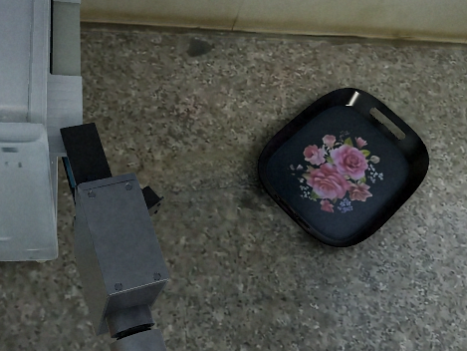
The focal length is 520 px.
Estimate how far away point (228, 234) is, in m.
0.765
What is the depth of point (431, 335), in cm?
74.8
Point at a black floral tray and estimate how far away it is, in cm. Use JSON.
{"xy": [350, 177], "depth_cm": 83.0}
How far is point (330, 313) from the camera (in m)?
0.739
